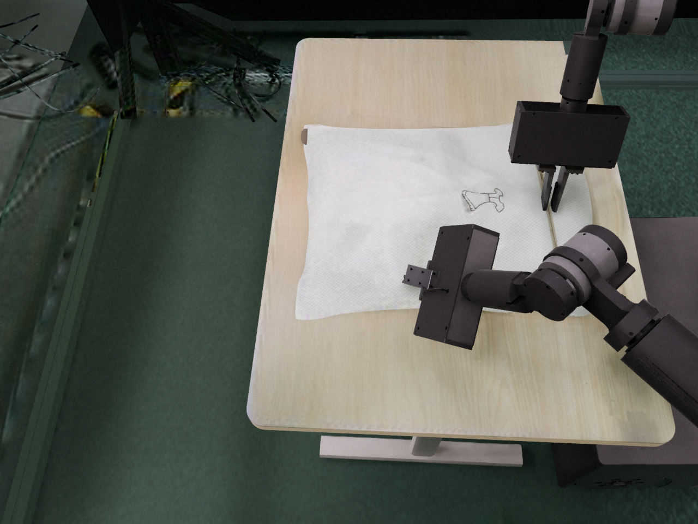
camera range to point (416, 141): 1.04 m
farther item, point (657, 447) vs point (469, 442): point (469, 442)
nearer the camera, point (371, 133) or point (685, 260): point (371, 133)
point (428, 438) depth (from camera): 1.21 m
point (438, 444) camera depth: 1.26 m
